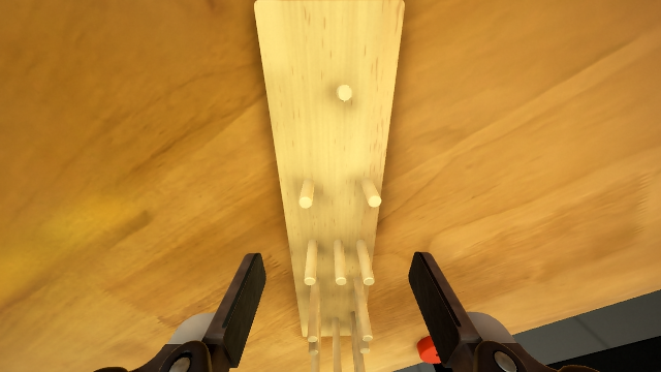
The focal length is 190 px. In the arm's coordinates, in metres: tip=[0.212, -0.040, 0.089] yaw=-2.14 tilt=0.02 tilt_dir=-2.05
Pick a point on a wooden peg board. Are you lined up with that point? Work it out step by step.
Wooden peg board: pixel (335, 92)
Spot straight below the gripper: (336, 241)
Error right in the picture ≈ -0.002 m
Error up in the picture ≈ 0.081 m
Picture right, in the arm's axes = (cos(yaw), sin(yaw)) = (cos(-2.14), sin(-2.14)) = (-0.539, -0.842)
Picture up, in the arm's axes = (-sin(yaw), cos(yaw)) = (0.842, -0.539)
Move = error right * picture right + error up * picture up = -0.002 * (-0.539, -0.842) + 0.081 * (0.842, -0.539) = (0.069, -0.042) m
New position = tip + move = (0.212, -0.040) + (0.069, -0.042) = (0.281, -0.082) m
Distance to move = sqrt(0.069^2 + (-0.042)^2) = 0.081 m
Lined up (within 0.02 m)? 0.081 >= 0.02, so no
